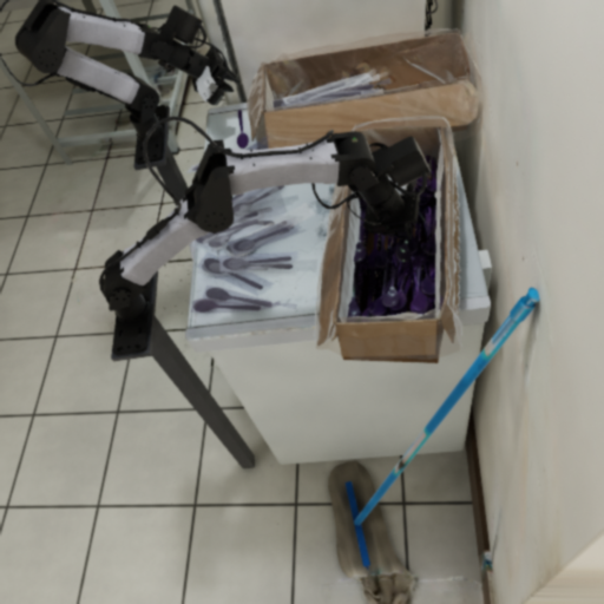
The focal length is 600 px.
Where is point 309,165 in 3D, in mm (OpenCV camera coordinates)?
(12, -220, 977)

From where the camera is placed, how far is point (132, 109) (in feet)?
4.893

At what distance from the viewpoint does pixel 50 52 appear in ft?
4.018

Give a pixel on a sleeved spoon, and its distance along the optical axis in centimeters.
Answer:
(263,208), 141.3 centimeters

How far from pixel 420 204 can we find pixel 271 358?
469mm

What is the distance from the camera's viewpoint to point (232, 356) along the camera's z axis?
1360 mm

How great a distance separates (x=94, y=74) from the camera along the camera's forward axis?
4.380 feet

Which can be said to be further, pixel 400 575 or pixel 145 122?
pixel 400 575

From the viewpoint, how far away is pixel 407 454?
56.03 inches

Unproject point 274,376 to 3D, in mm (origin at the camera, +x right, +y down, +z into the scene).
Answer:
(-66, 180, 1450)

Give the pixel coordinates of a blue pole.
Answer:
(510, 327)

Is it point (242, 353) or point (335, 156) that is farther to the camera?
point (242, 353)

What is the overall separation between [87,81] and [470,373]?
1021mm

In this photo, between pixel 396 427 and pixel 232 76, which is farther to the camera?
pixel 396 427

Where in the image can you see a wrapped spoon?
[333,86]

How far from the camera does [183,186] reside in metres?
1.697

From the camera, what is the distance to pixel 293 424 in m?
1.704

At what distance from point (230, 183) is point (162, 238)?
0.181 metres

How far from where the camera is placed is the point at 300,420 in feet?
5.523

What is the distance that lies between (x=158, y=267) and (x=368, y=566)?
1.219 m
